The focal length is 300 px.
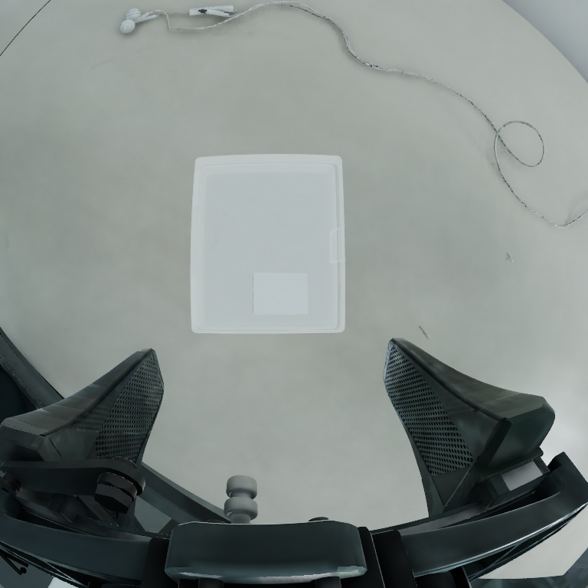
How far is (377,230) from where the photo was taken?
202 millimetres

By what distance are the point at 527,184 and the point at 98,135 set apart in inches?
15.05

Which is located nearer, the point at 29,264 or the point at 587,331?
the point at 29,264

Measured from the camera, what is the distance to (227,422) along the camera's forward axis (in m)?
0.202

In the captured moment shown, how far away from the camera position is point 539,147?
0.208 m

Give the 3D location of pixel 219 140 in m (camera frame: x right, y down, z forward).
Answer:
(-0.054, -0.112, 0.195)

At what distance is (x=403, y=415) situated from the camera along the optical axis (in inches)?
4.08

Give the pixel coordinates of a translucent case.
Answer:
[266, 203]

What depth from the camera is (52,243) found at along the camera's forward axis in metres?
0.191

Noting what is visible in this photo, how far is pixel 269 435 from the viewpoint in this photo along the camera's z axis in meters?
0.204

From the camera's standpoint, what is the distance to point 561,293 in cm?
21.3

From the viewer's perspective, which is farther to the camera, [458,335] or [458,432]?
[458,335]

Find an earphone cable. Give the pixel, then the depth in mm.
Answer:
[510,122], 166 mm

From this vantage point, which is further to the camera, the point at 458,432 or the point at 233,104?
the point at 233,104

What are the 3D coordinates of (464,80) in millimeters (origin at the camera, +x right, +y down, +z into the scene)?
(162, -203, 202)

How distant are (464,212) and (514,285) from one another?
79 mm

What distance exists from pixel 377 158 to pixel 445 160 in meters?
0.060

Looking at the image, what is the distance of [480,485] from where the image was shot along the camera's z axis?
0.055 meters

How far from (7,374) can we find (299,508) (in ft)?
0.899
